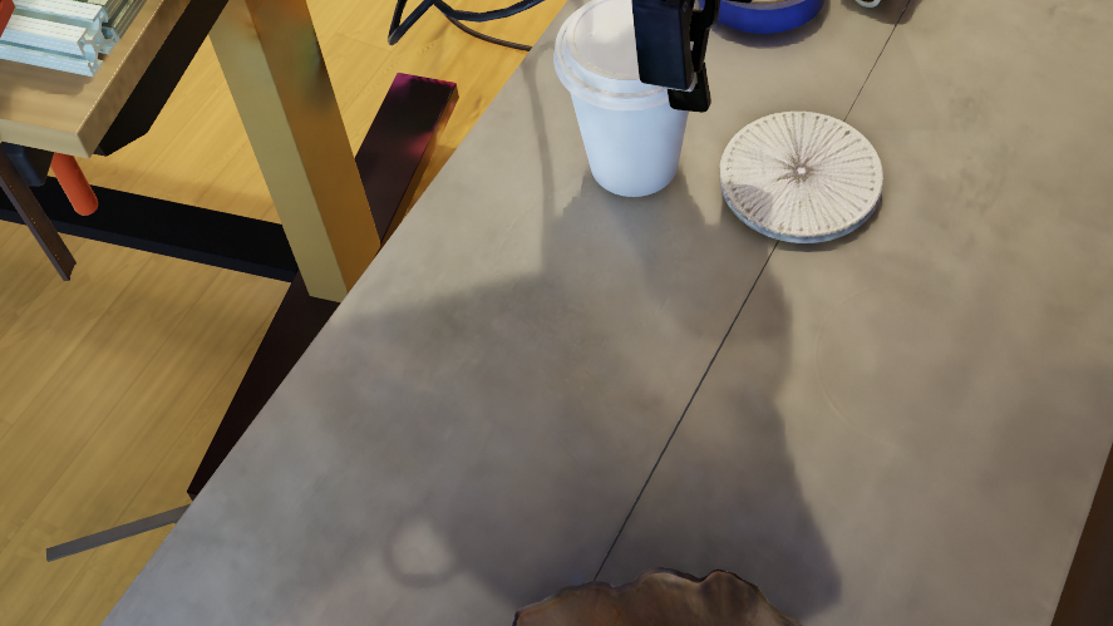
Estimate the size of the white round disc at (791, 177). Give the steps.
Real span ≈ 10.4 cm
Edges: (719, 177), (883, 177)
Apparent span = 883 - 719 = 164 px
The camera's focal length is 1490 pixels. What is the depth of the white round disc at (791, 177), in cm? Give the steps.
Distance = focal length * real span / apparent span = 1490 * 10.4 / 164 = 94.5 cm
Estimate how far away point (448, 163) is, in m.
0.980
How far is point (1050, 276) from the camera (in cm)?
89.7
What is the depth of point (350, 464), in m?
0.839
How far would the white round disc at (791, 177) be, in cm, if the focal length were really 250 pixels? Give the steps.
Distance = focal length * real span / apparent span = 250 * 10.4 / 164 = 15.9 cm
